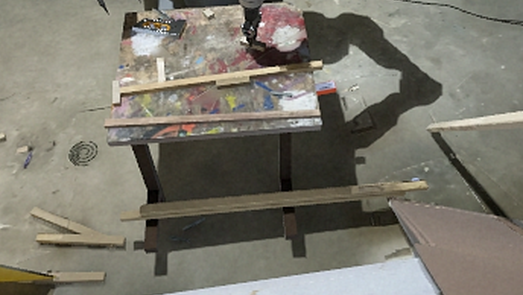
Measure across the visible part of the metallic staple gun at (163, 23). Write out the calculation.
Real span ≈ 15.1 cm
Opposite edges: (142, 19), (185, 27)
Span in the image = sqrt((185 - 142)^2 + (27 - 19)^2) = 44 px
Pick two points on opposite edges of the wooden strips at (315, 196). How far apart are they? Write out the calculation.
Real span ≈ 104.3 cm
Opposite edges: (120, 214), (428, 186)
Span in the image = sqrt((428 - 120)^2 + (214 - 186)^2) = 309 px
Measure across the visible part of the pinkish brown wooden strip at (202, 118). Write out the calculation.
Real span ≈ 64.7 cm
Opposite edges: (105, 124), (320, 113)
Span in the image = sqrt((320 - 105)^2 + (124 - 113)^2) = 215 px
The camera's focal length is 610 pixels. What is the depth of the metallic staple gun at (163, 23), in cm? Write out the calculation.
Depth = focal length * real span / span in the image = 610 * 15.1 / 44 = 209.3 cm
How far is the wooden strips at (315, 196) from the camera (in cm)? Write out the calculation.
Depth = focal length * real span / span in the image = 610 * 104.3 / 309 = 205.9 cm
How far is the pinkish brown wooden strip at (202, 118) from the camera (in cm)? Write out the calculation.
Depth = focal length * real span / span in the image = 610 * 64.7 / 215 = 183.6 cm
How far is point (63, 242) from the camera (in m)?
2.10
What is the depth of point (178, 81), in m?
1.92
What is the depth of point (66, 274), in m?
2.04
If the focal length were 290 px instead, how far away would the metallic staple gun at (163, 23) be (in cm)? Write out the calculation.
Depth = focal length * real span / span in the image = 290 * 15.1 / 44 = 99.5 cm
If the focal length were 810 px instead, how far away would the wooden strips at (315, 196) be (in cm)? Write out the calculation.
Depth = focal length * real span / span in the image = 810 * 104.3 / 309 = 273.4 cm
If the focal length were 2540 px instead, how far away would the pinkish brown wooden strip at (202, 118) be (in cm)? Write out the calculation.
Depth = focal length * real span / span in the image = 2540 * 64.7 / 215 = 764.4 cm
